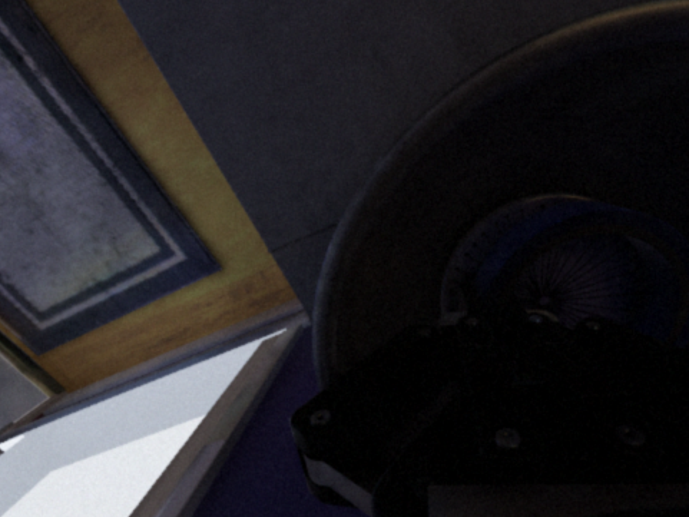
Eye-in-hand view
Compare the spot at [186, 186] with the spot at [547, 12]: which one is closer to the camera?
=> spot at [547, 12]
Report the depth difference of the spot at [685, 166] with respect to the spot at [575, 506]. Answer in cm. Digits only.
=> 6.2
Given 5 centimetres, is the spot at [585, 325] nearer the camera than that? (yes/no)
=> No
Of the spot at [261, 202] and the spot at [420, 214], is the latter farther from the camera? (yes/no)
=> No
For the log: distance between the spot at [261, 202] and the spot at [575, 506] in cm? Digits only.
=> 17.1
